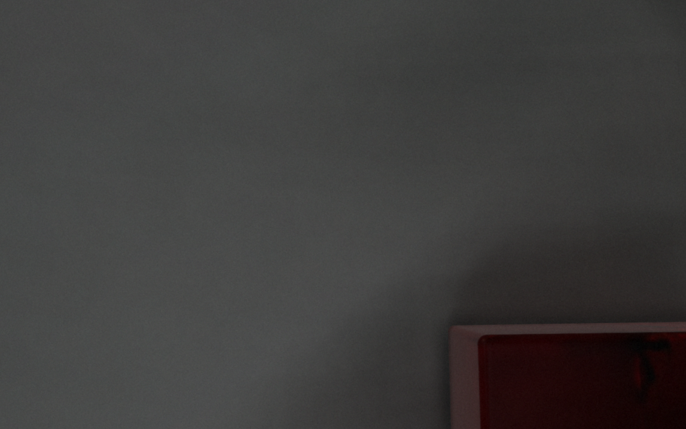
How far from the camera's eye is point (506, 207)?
15.5 centimetres

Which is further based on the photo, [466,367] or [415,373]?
[415,373]

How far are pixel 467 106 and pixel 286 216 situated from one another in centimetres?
4.3

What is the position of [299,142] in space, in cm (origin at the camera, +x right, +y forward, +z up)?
(-0.9, 15.9, 1.5)

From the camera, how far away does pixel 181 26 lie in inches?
6.42

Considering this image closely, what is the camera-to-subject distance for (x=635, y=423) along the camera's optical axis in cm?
10.2

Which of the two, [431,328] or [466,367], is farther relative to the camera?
[431,328]

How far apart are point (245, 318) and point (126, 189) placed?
36 mm

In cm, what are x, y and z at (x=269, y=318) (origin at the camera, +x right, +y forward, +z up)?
(-1.5, 15.5, -2.1)

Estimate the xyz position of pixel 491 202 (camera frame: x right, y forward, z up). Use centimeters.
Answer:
(3.0, 15.6, 0.2)

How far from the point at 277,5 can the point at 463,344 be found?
0.268 feet

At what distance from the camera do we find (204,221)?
0.158 meters

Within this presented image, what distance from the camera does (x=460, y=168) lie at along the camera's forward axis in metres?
0.157

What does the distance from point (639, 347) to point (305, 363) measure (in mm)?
70

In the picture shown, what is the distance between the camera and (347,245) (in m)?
0.156

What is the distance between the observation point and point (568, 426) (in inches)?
4.04

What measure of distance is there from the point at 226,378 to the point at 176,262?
2.5cm

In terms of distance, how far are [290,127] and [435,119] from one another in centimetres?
3.0

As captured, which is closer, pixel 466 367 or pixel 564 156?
pixel 466 367

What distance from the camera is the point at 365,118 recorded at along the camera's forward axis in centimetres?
15.9

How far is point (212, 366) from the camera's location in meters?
0.155
